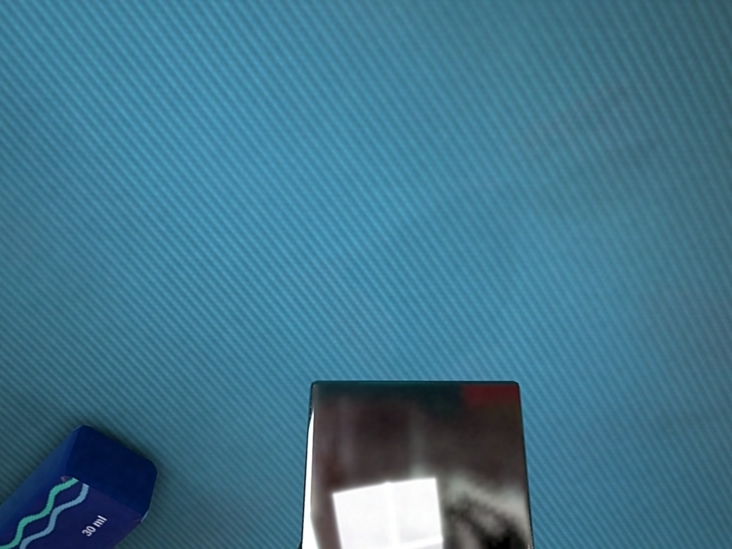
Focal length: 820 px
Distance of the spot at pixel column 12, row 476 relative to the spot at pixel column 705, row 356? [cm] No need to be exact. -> 19 cm
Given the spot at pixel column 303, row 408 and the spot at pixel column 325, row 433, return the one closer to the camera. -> The spot at pixel column 325, row 433
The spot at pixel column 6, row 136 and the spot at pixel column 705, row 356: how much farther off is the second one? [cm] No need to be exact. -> 3 cm
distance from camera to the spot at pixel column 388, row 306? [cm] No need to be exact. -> 21 cm
